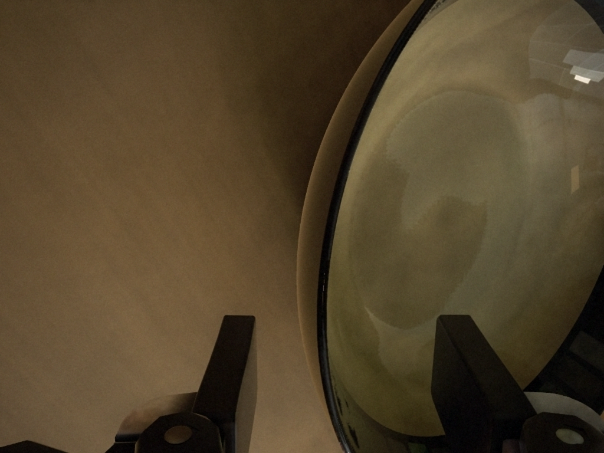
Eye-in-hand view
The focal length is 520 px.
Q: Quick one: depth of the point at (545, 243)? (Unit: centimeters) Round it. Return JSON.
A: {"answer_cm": 24}
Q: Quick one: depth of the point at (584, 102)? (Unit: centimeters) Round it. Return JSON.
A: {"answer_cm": 22}
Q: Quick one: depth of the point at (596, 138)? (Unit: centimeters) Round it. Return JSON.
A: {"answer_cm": 23}
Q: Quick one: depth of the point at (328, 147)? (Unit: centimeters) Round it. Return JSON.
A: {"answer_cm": 12}
